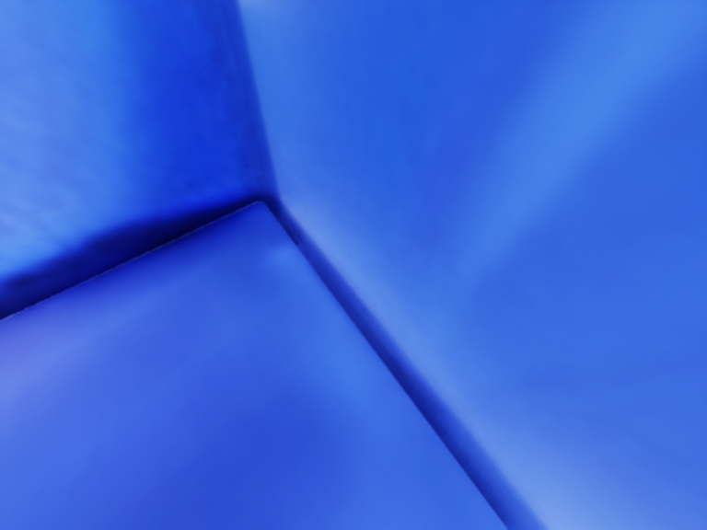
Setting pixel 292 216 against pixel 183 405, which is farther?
pixel 292 216

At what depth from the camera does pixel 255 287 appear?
0.068m

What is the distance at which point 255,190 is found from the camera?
89 millimetres

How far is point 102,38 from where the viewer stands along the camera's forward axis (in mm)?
50

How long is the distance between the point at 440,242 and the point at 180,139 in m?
0.079

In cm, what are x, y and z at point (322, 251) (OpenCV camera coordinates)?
(-1.0, -0.4, 7.6)

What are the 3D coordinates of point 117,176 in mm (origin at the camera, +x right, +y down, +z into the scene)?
(-64, -24, 63)

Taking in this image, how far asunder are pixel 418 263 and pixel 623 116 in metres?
0.028

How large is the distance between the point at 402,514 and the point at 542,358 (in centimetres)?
3.9

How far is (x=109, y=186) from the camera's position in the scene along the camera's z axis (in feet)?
0.206

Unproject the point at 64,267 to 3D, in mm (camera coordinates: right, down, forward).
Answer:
(-82, 1, 65)

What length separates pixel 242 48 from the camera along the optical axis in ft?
0.203

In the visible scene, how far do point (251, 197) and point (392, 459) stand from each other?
9.2 cm

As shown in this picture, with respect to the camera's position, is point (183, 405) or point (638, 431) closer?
point (638, 431)

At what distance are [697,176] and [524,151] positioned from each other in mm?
11

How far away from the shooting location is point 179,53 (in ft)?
0.192

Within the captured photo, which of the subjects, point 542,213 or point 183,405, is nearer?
point 542,213

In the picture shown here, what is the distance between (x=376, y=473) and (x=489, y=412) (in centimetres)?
2.5

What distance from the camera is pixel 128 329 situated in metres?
0.060

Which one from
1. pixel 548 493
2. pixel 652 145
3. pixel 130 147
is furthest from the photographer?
pixel 130 147

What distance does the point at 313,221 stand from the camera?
0.072 m

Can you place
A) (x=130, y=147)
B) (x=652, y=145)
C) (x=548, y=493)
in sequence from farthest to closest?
(x=130, y=147) → (x=548, y=493) → (x=652, y=145)

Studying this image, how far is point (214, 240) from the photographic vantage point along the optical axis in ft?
0.256
